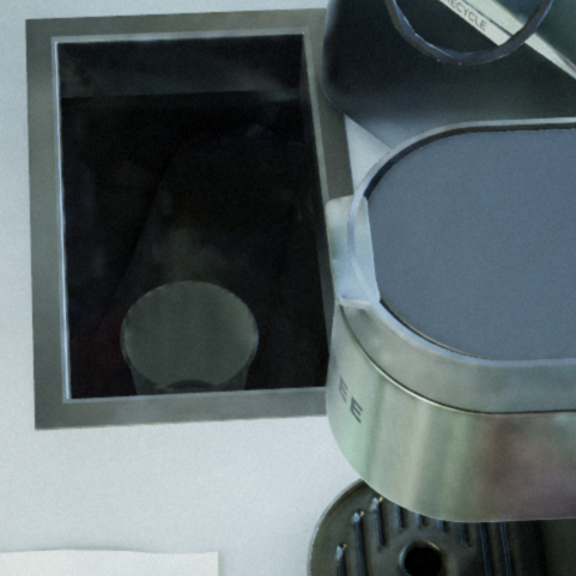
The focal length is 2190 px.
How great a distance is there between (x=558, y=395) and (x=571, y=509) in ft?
0.315

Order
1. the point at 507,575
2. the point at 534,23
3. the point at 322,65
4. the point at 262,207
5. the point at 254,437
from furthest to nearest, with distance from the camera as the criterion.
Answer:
the point at 262,207, the point at 322,65, the point at 254,437, the point at 507,575, the point at 534,23

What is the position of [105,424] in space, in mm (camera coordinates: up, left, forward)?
(-73, 98, 1174)

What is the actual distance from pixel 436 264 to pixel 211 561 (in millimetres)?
336

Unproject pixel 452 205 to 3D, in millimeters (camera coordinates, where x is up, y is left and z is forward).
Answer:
(33, -65, 863)

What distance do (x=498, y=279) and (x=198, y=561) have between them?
346 mm

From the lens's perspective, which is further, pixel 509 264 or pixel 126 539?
pixel 126 539

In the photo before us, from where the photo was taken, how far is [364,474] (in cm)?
92.8

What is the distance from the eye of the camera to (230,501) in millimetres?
1154

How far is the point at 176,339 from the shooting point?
1.464 meters

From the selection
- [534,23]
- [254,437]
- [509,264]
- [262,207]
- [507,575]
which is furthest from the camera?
[262,207]

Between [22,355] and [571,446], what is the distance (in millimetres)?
415

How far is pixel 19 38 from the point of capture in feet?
4.337

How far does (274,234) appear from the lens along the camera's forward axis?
1495 millimetres

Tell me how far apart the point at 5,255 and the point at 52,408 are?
0.105m

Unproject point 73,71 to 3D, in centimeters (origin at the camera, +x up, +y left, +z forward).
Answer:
(13.4, 13.2, 134.6)

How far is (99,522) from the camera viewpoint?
114.3cm

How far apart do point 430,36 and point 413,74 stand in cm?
3.9

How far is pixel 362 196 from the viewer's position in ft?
2.829

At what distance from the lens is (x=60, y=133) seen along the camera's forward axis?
128.9 centimetres

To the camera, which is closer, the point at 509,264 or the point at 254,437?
the point at 509,264

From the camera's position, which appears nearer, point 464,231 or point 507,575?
point 464,231

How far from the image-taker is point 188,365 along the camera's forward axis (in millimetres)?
1486
